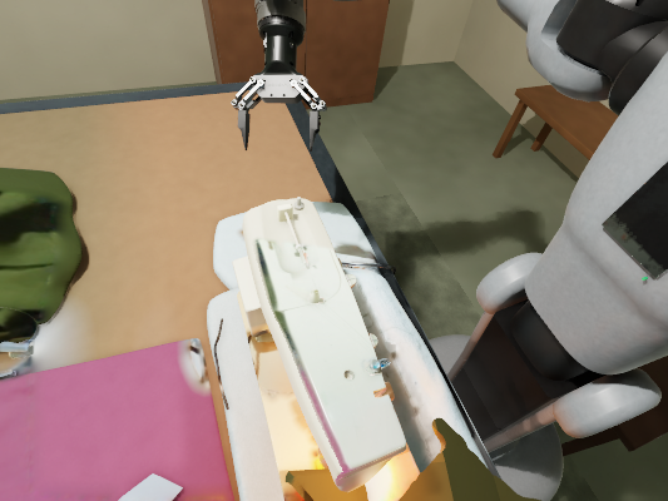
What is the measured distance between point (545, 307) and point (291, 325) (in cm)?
35.4

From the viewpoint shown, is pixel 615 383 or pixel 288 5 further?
pixel 288 5

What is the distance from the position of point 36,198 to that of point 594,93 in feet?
3.350

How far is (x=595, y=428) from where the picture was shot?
493 mm

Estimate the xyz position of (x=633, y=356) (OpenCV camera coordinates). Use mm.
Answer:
(345, 122, 417)

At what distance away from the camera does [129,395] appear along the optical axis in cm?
61.5

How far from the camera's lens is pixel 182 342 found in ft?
2.218

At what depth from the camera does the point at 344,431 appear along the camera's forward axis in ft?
1.097

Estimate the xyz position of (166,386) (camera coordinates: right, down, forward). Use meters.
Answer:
(-0.279, 0.227, 0.628)

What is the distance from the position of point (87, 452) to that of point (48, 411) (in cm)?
9.8

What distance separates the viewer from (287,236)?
48.5 cm

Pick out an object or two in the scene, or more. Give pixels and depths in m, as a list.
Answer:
- olive green fabric (18, 226): 0.773 m

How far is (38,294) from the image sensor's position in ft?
2.262

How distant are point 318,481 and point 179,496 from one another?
0.723 ft

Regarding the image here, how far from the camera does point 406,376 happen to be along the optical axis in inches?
24.83

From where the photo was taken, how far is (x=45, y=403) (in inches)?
23.59

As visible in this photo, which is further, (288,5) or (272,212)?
(288,5)

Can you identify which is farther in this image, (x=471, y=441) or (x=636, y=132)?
(x=471, y=441)
